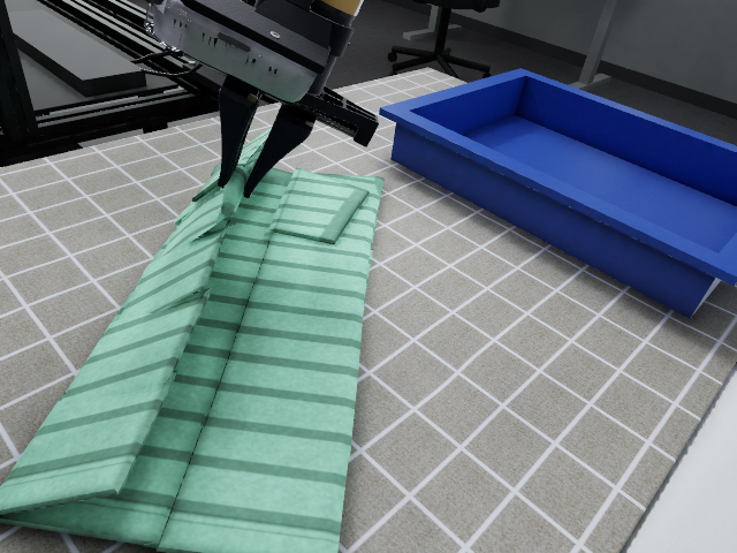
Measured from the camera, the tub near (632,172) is 667 millimeters away.
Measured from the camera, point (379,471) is 315 millimeters away.
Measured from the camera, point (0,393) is 328 millimeters away.
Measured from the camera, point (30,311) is 382 millimeters away.
